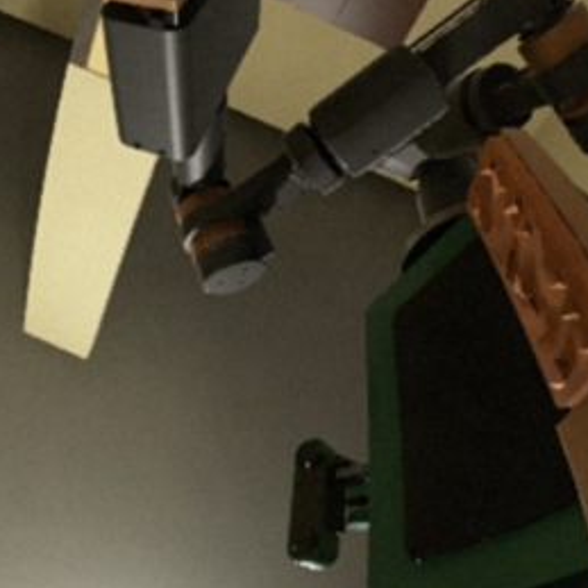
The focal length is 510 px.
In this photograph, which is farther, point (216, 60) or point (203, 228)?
point (203, 228)

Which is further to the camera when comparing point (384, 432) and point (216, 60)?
point (384, 432)

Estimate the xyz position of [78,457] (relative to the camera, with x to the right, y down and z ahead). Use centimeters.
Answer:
(-78.6, 66.4, 176.8)

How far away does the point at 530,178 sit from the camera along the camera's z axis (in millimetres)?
56

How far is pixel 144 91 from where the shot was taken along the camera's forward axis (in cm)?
22.1

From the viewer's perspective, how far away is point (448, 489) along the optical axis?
33.0 cm

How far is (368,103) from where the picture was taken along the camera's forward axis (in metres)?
0.319

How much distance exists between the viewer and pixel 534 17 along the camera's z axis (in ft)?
0.926

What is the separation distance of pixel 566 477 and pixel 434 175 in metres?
0.419

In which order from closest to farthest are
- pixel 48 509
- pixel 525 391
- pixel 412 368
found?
pixel 525 391 < pixel 412 368 < pixel 48 509

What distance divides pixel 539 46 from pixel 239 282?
28.3 cm

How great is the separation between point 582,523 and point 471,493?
87 mm

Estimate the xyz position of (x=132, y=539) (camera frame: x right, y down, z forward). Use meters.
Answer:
(-0.551, 0.938, 1.684)

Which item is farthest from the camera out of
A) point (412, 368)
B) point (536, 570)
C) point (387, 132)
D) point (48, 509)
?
point (48, 509)

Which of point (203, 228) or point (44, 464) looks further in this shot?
point (44, 464)

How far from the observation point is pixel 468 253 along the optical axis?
0.413 m

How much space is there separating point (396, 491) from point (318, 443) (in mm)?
220

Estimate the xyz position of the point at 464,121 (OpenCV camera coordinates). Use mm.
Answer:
(161, -151, 432)

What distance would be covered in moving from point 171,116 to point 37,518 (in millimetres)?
1811

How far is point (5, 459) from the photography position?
5.292 feet

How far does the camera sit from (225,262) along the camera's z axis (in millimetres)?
361

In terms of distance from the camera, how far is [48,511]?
1590 mm

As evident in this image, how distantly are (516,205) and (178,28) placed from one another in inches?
7.15
